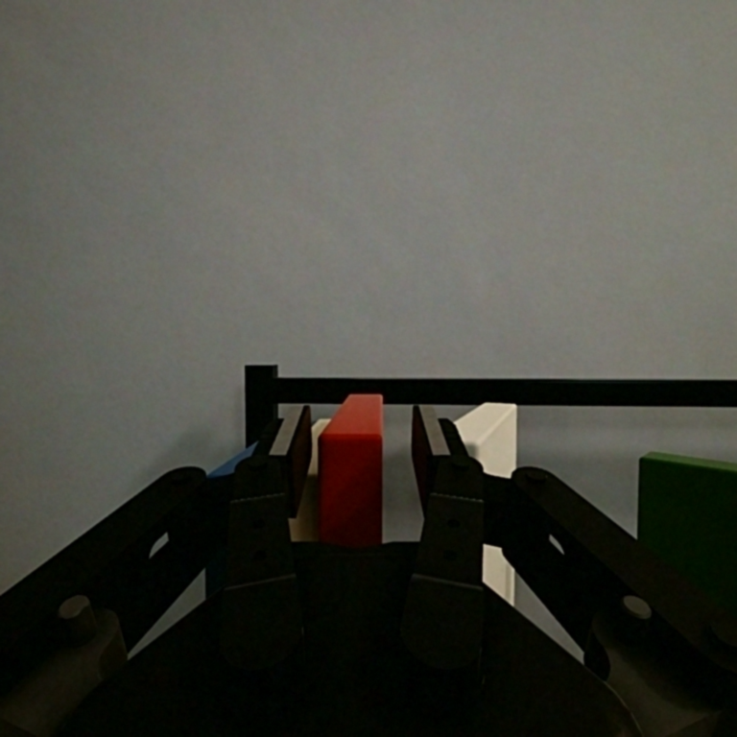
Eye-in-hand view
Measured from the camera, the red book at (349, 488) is 6.2 inches away.
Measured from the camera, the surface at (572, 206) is 14.6 inches away.
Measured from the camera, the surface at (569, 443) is 14.9 inches away.
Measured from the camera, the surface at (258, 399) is 13.6 inches away.
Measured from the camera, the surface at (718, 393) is 12.8 inches away.
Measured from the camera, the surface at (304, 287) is 15.3 inches away.
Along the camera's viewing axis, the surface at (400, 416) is 15.3 inches out.
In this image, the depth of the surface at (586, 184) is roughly 14.6 inches.
